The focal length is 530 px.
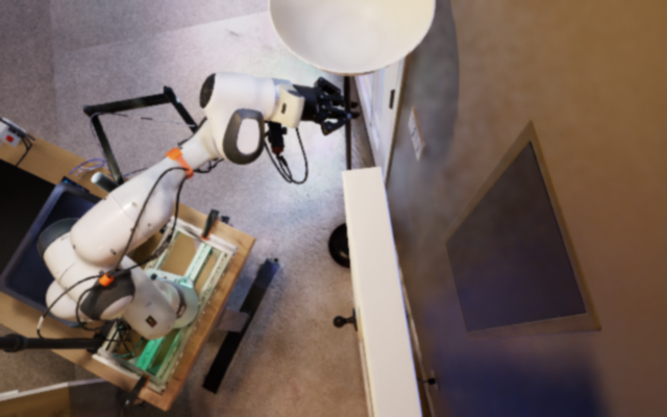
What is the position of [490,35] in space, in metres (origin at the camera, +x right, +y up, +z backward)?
(0.214, 0.235, -0.721)

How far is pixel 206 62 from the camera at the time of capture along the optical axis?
2.783m

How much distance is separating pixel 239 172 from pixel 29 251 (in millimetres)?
1191

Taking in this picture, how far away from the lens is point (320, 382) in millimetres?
2339

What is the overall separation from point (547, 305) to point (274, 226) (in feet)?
6.255

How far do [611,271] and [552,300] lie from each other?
171 mm

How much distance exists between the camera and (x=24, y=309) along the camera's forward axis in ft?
5.672

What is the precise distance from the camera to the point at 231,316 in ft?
6.572

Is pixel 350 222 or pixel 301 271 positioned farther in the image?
pixel 301 271

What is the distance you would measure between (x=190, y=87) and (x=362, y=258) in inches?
99.91

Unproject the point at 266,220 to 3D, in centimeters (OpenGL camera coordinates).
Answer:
(-32.4, -5.8, -254.0)

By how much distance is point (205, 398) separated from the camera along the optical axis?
7.691ft

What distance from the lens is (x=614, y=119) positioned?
1.535 feet

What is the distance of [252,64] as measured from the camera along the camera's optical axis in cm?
276.7

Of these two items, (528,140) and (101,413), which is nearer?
(528,140)

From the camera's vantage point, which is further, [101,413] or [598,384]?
[101,413]

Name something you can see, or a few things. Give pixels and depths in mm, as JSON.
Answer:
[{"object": "white door", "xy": [392, 329], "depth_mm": 410}]

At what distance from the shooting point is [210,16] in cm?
285.8
